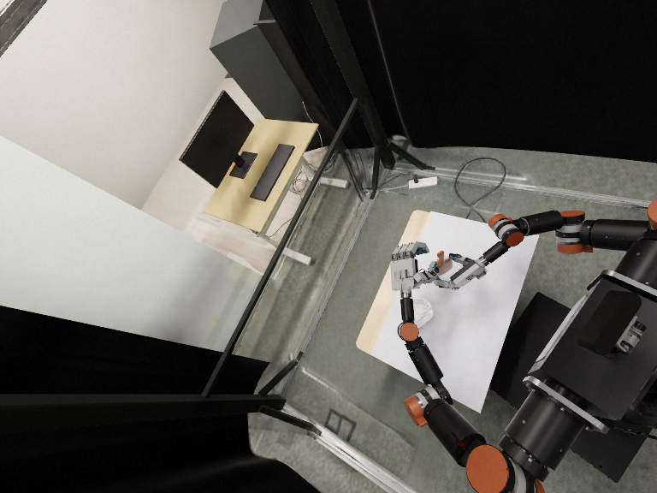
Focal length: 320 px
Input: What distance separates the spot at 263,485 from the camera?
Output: 1.73 meters, roughly.
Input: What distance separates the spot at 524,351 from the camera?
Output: 1.46 meters, roughly.
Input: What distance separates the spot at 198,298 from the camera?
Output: 2.11 meters, roughly.
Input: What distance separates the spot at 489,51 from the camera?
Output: 1.64 meters, roughly.
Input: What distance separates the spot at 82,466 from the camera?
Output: 1.27 meters, roughly.
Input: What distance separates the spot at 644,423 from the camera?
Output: 1.10 meters, roughly.
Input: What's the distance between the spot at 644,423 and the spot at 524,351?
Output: roughly 0.43 meters
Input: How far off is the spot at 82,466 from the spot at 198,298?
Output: approx 1.00 meters
